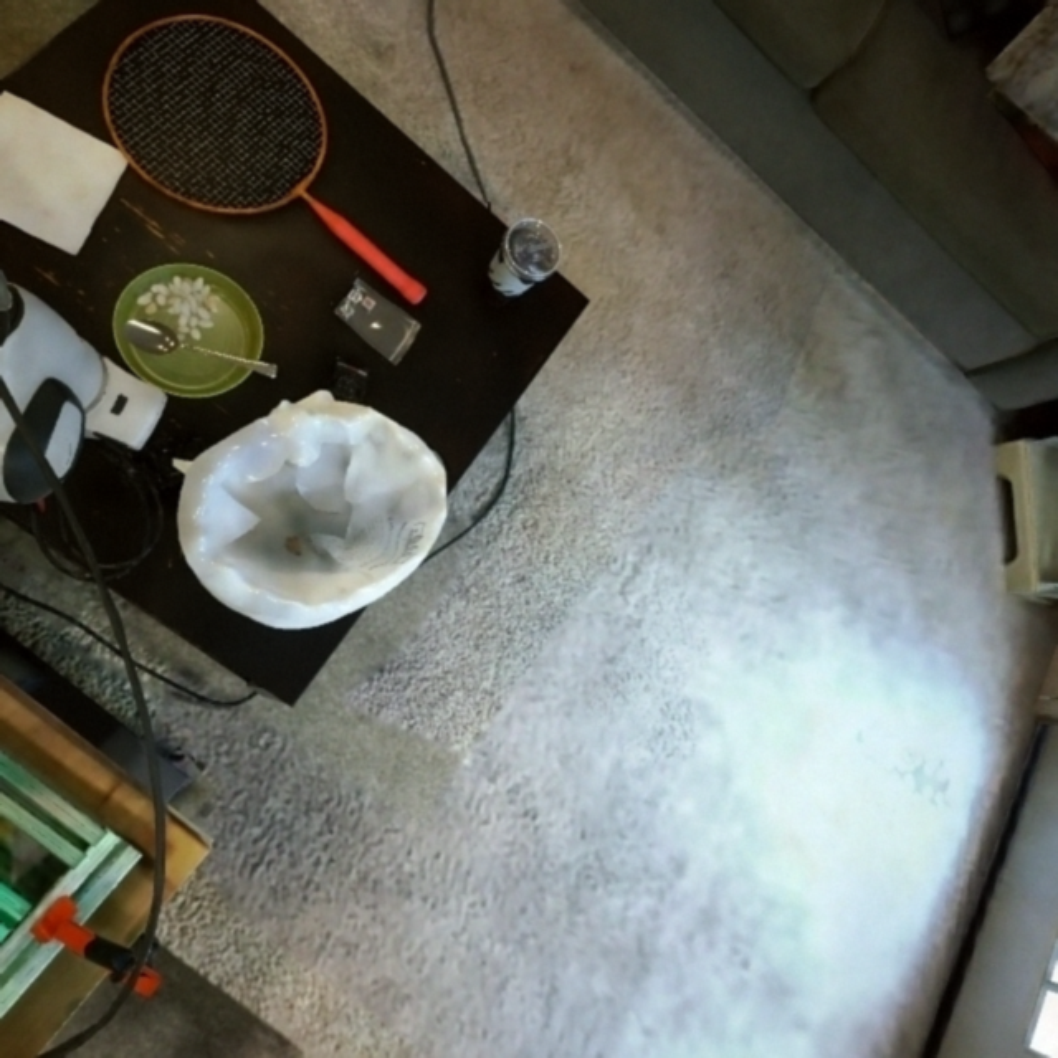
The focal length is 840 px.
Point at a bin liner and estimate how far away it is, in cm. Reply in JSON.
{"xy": [271, 524], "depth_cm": 107.4}
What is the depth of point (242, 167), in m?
1.195
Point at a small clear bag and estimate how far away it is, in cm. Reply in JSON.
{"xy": [372, 326], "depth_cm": 122.8}
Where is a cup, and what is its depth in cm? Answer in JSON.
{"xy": [500, 288], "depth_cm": 125.5}
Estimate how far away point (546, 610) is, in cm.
170.7
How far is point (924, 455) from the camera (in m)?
2.182
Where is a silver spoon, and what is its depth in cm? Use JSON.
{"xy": [139, 334], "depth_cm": 110.7}
